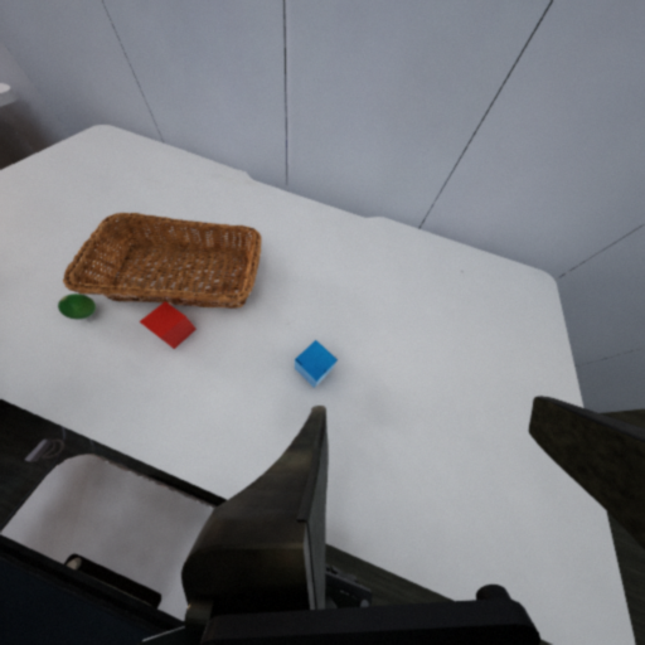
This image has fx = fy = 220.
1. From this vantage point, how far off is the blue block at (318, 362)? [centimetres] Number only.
36.2
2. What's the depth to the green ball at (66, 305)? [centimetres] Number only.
36.6
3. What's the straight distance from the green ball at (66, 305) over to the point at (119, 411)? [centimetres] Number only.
19.7
